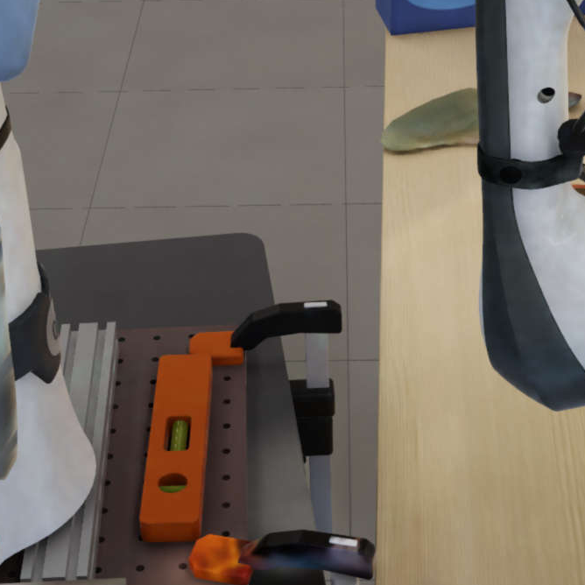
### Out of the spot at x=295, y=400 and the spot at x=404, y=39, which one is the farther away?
spot at x=404, y=39

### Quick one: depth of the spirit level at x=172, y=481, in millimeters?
919

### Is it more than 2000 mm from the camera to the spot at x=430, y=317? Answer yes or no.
no

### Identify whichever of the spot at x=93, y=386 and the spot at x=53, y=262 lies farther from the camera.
spot at x=53, y=262

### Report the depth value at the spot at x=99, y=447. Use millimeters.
927

